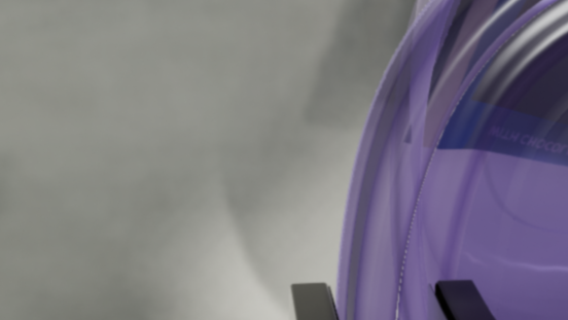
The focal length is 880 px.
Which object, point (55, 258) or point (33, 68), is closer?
point (33, 68)

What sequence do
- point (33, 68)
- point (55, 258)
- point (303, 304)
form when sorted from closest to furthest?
point (303, 304) < point (33, 68) < point (55, 258)

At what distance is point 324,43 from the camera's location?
0.233 meters

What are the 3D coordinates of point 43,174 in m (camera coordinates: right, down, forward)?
(-0.068, 0.004, 0.248)

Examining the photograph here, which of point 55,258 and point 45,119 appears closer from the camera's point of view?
point 45,119

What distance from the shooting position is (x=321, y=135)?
24.7 cm

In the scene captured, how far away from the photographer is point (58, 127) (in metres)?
0.241

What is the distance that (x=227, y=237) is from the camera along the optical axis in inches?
10.32

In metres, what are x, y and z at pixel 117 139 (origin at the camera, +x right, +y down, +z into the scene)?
(-0.046, -0.006, 0.244)

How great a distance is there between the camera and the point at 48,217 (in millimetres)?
256

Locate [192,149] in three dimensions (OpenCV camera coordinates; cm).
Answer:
(-2.6, -0.3, 24.7)

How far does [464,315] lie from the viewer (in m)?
0.153

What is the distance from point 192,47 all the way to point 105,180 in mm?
48

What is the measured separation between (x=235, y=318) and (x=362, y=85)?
8.8 centimetres

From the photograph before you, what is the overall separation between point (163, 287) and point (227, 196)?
3.9 cm

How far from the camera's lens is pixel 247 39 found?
23.2cm

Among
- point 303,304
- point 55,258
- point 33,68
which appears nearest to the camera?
point 303,304

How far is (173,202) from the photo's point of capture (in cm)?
25.5

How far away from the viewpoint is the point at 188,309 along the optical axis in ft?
0.903

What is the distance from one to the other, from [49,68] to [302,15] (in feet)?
0.222

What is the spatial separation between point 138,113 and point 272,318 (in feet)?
0.269
